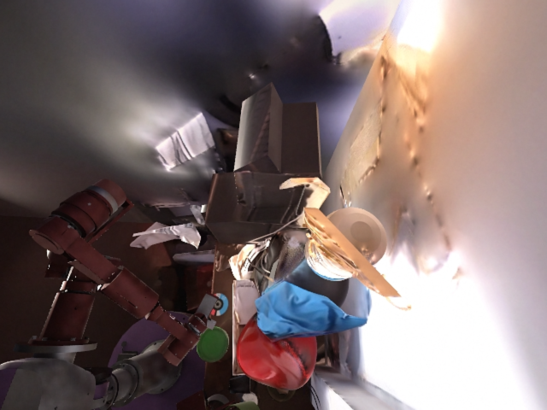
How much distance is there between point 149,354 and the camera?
119.3 centimetres

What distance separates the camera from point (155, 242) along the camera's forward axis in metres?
1.257

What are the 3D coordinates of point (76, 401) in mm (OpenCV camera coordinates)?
(-505, 505, 629)

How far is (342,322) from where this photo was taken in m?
0.703

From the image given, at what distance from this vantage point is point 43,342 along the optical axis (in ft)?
2.013

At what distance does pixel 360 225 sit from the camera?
55.4 centimetres

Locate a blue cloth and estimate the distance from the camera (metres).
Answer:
(307, 311), 0.691 metres

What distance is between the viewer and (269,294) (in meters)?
0.721

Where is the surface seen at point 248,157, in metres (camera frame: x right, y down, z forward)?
(-0.064, -0.121, 0.625)

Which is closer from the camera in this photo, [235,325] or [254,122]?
[254,122]

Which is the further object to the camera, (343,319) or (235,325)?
(235,325)

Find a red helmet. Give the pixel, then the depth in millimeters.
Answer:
(289, 373), 690 millimeters

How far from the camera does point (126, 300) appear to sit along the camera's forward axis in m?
0.491

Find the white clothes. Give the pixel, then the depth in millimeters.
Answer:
[186, 232], 981 millimeters

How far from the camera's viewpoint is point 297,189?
28.12 inches

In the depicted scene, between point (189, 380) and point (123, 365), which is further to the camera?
point (189, 380)

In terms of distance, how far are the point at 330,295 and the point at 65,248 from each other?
0.654 m

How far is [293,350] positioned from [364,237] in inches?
15.69

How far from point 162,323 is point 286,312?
12.63 inches

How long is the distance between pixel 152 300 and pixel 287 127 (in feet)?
1.807
